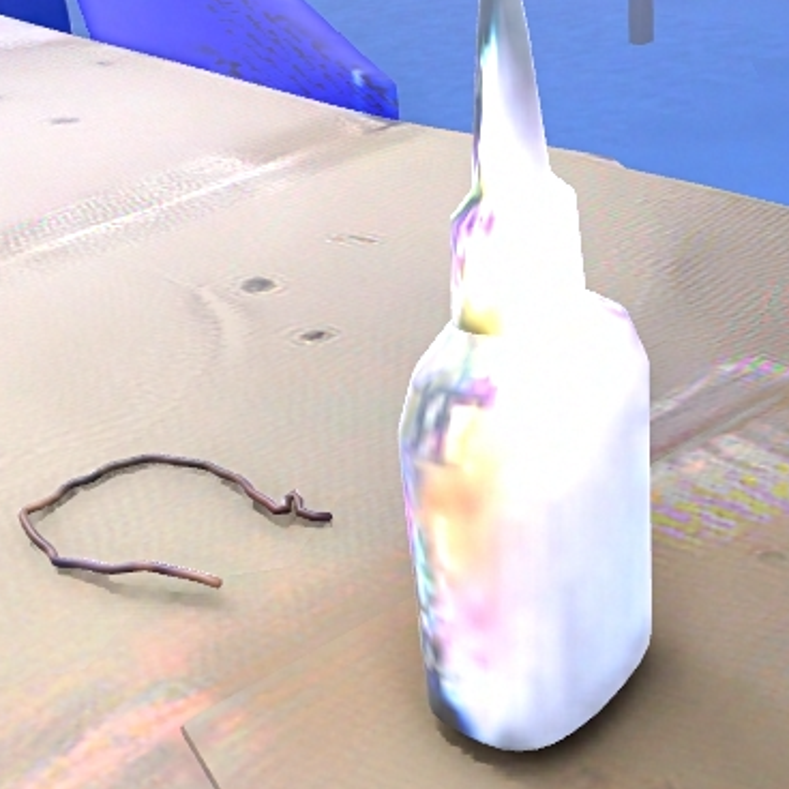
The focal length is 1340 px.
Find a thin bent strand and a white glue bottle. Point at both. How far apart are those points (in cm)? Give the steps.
Thin bent strand: pixel (35, 537), depth ≈ 27.3 cm
White glue bottle: pixel (515, 363), depth ≈ 17.3 cm
Offset across the image ≈ 8.3 cm
Depth offset = 27.3 - 17.3 = 10.0 cm
Total distance = sqrt(offset across the image^2 + depth offset^2) = sqrt(8.3^2 + 10.0^2) = 13.0 cm
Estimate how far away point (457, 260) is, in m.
0.177
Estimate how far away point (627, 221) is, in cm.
37.2
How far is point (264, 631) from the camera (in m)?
0.239
